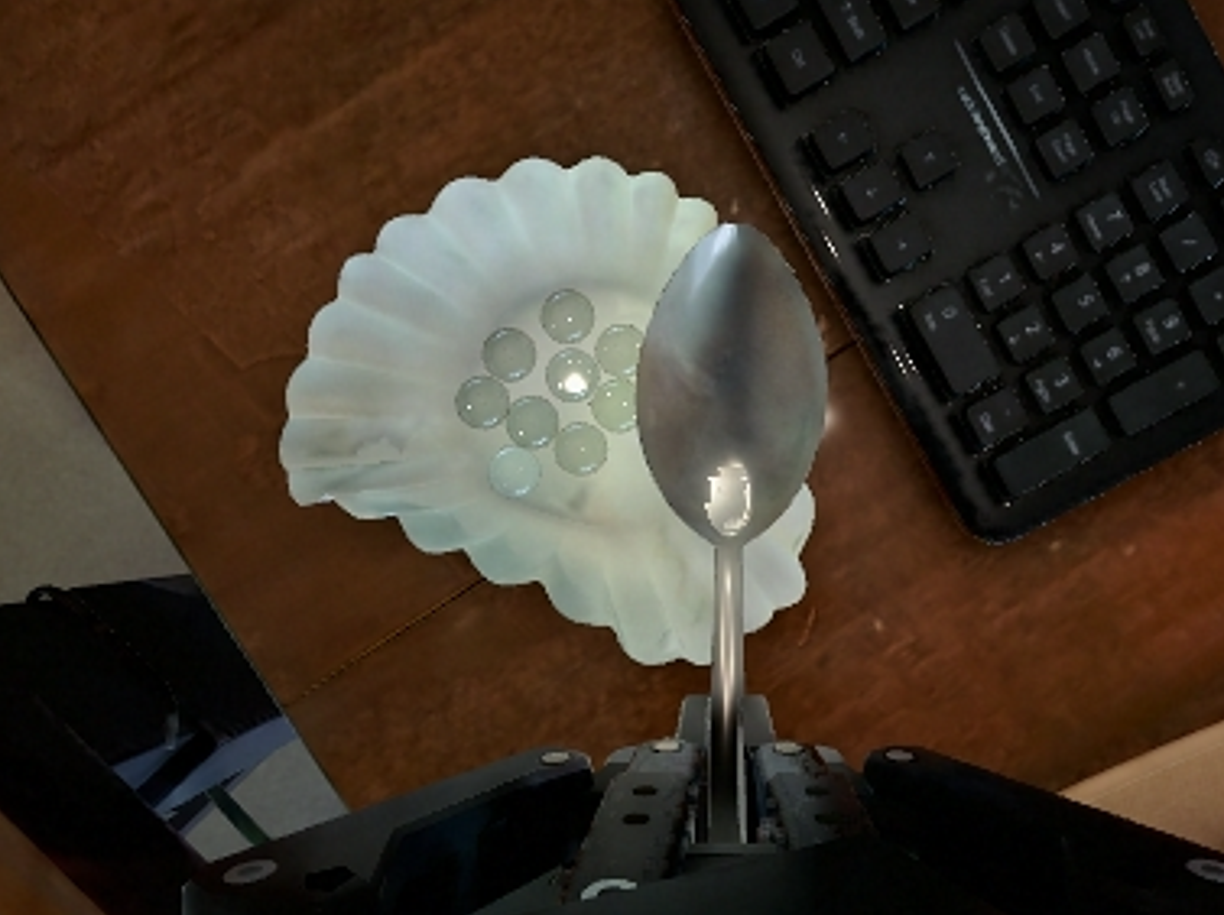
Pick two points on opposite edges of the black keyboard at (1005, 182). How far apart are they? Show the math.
Physical size ≈ 14.1 cm
Opposite edges: (821, 282), (1221, 65)
Size in pixels = √((1221 − 821)² + (282 − 65)²) = 455 px
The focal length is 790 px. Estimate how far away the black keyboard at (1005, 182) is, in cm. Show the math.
Depth = focal length × physical size / size in pixels = 790 × 14.1 / 455 = 24.5 cm
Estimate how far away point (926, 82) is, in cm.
25.4
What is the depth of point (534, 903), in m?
0.093
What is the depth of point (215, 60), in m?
0.270
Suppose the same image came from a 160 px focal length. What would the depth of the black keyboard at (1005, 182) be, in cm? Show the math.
Depth = focal length × physical size / size in pixels = 160 × 14.1 / 455 = 5.0 cm
